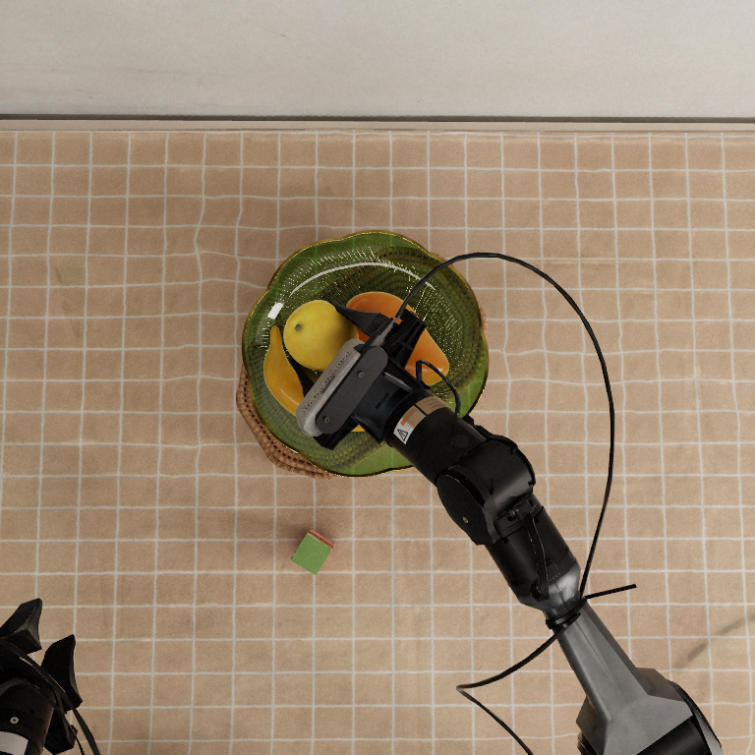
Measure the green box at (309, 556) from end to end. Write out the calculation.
True size ≈ 3.7 cm
Edges: (303, 568), (320, 539)
Apparent size = √((320 - 303)² + (568 - 539)²) = 34 px
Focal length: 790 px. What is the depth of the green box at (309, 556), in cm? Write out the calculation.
Distance from the camera = focal length × true size / apparent size = 790 × 3.7 / 34 = 86.0 cm
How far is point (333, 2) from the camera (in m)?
0.77
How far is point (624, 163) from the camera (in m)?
1.01
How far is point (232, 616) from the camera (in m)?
0.94
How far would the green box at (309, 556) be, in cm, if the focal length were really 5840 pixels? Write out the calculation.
Distance from the camera = focal length × true size / apparent size = 5840 × 3.7 / 34 = 635.5 cm
